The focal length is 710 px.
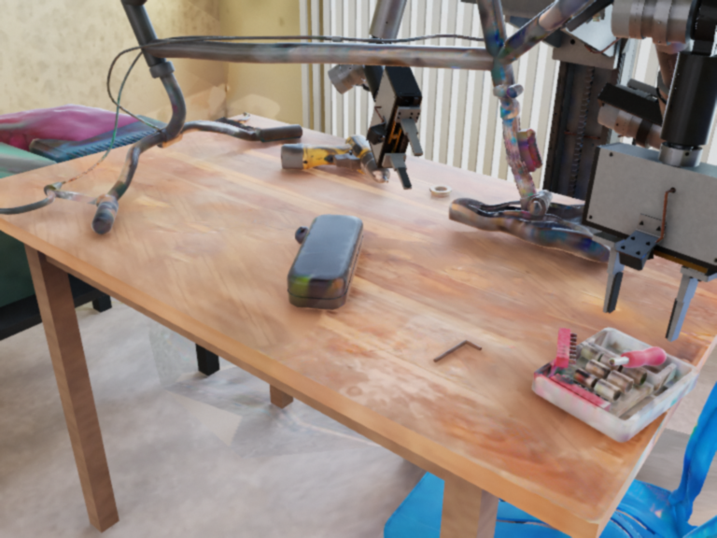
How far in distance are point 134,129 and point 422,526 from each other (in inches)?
50.30

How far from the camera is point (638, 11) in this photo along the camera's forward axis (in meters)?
0.624

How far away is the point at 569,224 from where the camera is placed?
1043 millimetres

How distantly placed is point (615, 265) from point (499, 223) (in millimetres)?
374

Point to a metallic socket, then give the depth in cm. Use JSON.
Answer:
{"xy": [602, 386], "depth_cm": 74.1}

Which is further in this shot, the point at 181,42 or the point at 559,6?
the point at 181,42

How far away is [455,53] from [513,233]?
0.284 metres

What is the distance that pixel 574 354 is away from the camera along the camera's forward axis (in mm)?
785

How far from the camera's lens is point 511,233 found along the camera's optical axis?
1.099 meters

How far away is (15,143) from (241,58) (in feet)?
3.049

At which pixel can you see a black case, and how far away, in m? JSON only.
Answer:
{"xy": [317, 274], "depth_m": 0.919}

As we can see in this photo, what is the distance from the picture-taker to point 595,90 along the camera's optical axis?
4.948 ft

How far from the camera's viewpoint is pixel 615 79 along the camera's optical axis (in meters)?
1.431

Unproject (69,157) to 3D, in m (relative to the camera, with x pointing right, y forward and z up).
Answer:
(-0.681, 1.666, 0.263)

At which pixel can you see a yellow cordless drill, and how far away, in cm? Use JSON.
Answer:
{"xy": [347, 158], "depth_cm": 135.3}

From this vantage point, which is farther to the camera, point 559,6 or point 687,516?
point 687,516

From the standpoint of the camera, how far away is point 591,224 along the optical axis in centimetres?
73.2

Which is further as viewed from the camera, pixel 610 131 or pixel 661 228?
pixel 610 131

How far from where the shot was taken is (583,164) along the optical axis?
1584mm

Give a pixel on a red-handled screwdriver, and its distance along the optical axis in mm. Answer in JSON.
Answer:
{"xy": [645, 355], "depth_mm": 757}

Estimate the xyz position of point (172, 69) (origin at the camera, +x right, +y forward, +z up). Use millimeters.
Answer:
(-340, 1290, 364)
